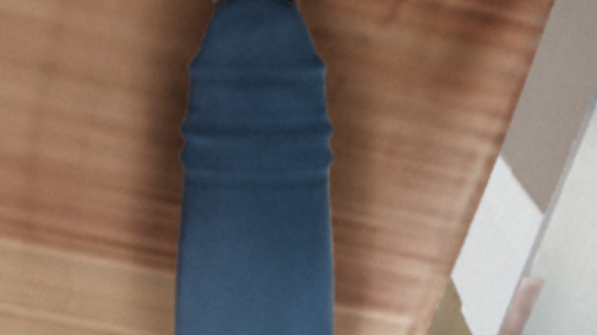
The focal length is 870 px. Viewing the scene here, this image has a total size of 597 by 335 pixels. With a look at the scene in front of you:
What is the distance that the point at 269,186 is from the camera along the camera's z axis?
108 millimetres

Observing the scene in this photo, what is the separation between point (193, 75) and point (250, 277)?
2.7 cm

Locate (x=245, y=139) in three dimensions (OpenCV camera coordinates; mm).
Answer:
(-7, -3, 106)

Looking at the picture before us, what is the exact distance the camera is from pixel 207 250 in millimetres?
110

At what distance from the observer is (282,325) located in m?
0.115

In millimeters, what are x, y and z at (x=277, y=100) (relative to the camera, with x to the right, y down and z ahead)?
(-3, -8, 106)

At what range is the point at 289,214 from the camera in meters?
0.109

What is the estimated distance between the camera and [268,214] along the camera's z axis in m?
0.109

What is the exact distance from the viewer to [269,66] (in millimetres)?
105

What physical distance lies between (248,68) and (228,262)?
0.025 metres

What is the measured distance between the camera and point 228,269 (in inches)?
4.36

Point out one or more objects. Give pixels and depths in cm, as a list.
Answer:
- spoon [266,59]: 10.5 cm

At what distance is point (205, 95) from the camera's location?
0.106 metres
